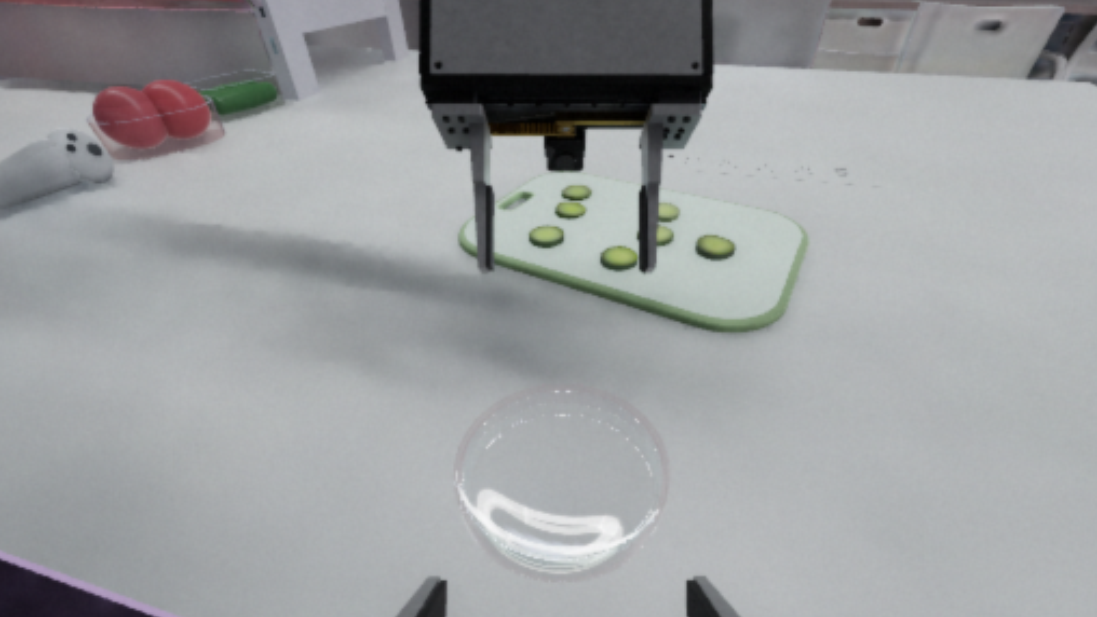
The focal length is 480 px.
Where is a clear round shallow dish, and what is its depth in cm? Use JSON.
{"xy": [588, 490], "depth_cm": 22.0}
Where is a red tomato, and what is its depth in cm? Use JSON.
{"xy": [113, 106], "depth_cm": 57.4}
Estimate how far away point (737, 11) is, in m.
0.969
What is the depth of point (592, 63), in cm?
24.7
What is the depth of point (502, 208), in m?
0.484
